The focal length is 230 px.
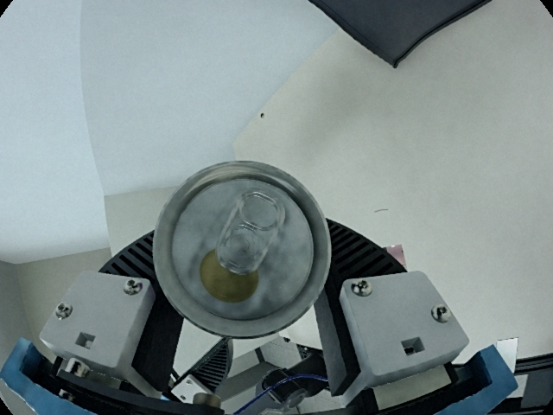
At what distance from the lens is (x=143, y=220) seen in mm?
729

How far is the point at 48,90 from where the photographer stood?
0.28 meters

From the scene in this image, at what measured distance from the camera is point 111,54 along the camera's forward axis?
225mm

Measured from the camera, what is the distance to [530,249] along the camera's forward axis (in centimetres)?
15.3

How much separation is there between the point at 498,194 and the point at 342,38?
0.34 metres

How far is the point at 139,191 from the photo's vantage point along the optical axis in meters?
0.75

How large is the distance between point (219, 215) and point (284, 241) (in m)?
0.02

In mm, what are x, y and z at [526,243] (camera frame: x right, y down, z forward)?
(301, 43, 158)

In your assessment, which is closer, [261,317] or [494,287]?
[261,317]

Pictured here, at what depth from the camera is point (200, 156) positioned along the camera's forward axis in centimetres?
67.3

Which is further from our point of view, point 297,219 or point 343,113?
point 343,113

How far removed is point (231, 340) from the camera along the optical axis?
8.01 inches

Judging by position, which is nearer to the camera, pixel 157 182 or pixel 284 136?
pixel 284 136

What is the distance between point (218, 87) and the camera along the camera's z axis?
40.6 cm

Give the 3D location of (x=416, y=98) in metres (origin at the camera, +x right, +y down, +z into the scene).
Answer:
(0.192, -0.150, 0.253)

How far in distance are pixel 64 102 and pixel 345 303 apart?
0.65 metres

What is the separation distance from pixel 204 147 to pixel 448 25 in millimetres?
631
